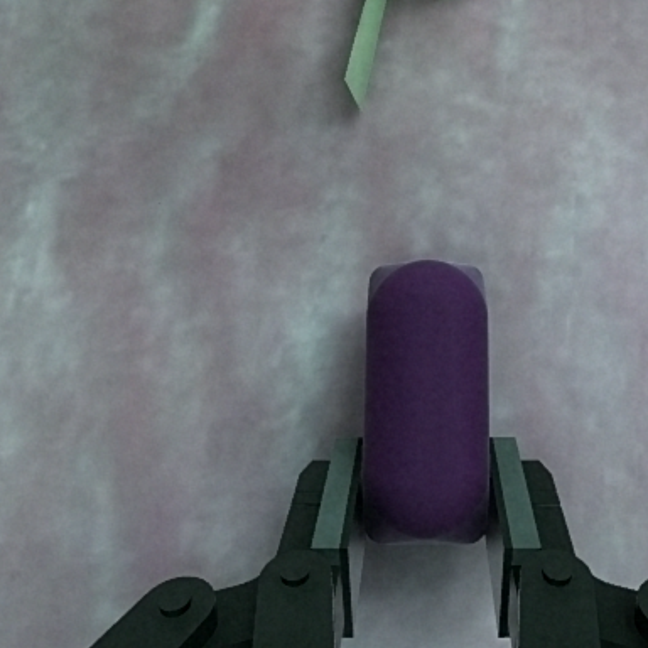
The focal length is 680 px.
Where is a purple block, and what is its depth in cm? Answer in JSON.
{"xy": [431, 395], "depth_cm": 13.0}
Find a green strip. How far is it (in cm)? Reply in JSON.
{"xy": [363, 53], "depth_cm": 19.3}
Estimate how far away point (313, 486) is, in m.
0.142
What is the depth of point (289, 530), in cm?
13.0
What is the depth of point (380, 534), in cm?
14.1
